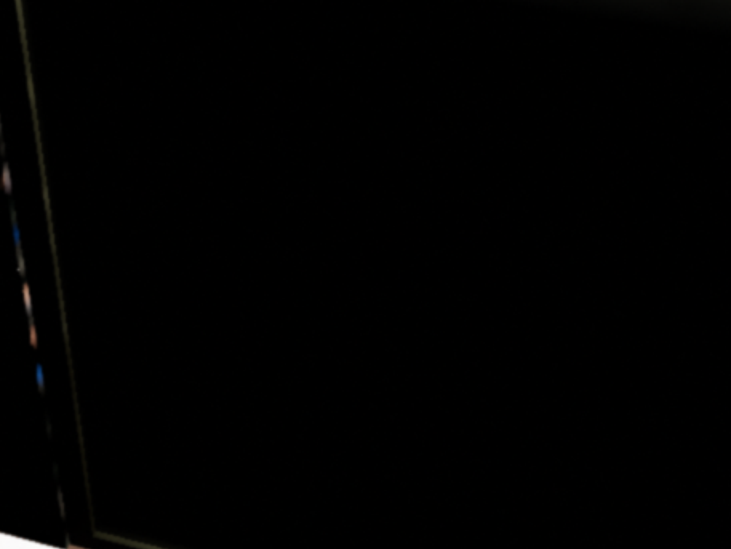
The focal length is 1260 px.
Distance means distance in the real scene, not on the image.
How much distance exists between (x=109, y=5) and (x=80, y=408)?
106.7 cm

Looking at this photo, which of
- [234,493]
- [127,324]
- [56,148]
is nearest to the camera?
[56,148]

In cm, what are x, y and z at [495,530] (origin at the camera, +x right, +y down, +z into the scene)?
(27.8, 55.1, 273.2)

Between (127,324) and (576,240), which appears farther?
(127,324)

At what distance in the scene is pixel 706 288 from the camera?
2.188 metres

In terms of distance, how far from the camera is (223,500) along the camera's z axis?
9.533 ft

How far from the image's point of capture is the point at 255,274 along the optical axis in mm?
2422

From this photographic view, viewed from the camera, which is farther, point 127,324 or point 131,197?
point 127,324

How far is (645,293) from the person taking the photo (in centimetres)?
222.6

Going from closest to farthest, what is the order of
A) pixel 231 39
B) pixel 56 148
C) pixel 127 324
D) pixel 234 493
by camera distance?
pixel 231 39
pixel 56 148
pixel 127 324
pixel 234 493

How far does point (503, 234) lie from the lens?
2217mm

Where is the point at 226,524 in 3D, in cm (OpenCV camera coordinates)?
(-32.9, 59.1, 296.2)

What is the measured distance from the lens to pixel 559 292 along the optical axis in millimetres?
2270

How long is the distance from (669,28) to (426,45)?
1.215ft

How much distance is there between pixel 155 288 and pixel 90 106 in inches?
16.94

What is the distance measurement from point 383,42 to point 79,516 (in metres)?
1.595

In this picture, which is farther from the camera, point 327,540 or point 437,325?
point 327,540

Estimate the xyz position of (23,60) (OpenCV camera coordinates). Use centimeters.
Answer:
(-60.8, -38.1, 219.9)

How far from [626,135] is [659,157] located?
66 millimetres

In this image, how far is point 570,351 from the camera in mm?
2353

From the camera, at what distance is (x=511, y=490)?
2638 mm

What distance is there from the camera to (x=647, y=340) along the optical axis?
229.2 cm

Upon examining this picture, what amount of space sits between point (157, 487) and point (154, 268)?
69.4cm
